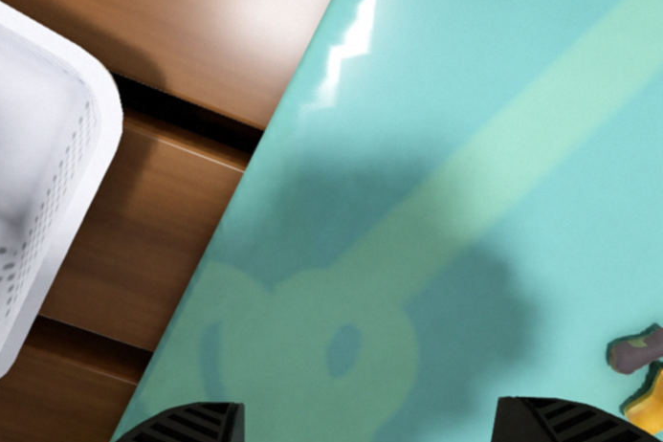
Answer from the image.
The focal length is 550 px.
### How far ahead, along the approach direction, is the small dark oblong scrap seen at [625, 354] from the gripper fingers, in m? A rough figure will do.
0.06

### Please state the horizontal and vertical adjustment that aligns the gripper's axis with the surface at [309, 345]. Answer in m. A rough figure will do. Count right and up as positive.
[-0.01, -0.02]

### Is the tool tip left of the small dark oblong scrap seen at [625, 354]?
yes

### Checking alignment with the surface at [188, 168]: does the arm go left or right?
left

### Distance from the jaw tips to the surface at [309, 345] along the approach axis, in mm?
64

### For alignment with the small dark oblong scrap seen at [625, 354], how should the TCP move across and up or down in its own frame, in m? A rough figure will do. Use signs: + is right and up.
[0.08, -0.02]

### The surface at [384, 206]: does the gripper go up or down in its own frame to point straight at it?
up

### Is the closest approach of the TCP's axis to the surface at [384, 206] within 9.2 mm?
no

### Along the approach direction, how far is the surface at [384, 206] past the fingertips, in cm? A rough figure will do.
6

